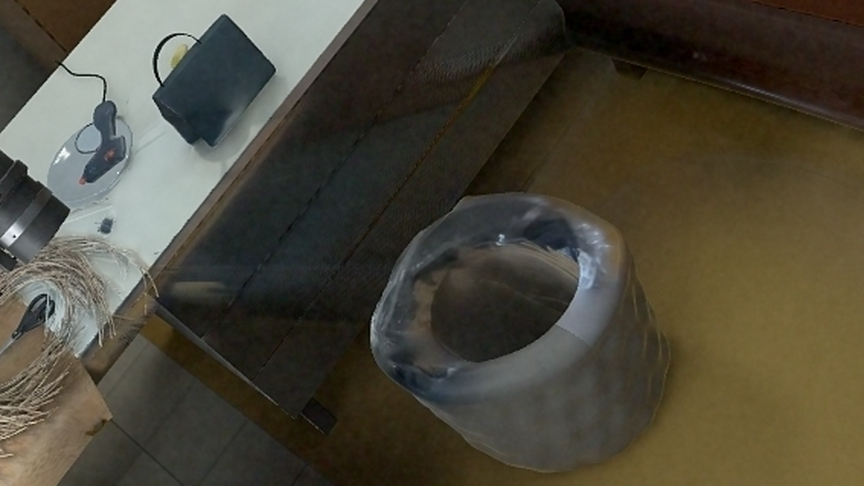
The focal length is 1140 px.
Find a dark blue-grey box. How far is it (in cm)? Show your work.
Position in the image: (224, 90)
Endpoints: (163, 118), (246, 35)
Size in the image = √((246 - 163)² + (118 - 35)²) = 117 px
Actual size ≈ 20.5 cm
Depth = focal length × actual size / size in the image = 1140 × 20.5 / 117 = 199.7 cm
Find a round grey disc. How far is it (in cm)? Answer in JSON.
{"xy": [70, 163], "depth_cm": 217.4}
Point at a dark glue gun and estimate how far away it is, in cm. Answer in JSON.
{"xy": [95, 169], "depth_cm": 208.6}
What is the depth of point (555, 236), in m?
1.92
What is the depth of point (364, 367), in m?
2.45
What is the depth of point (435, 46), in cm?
219.1
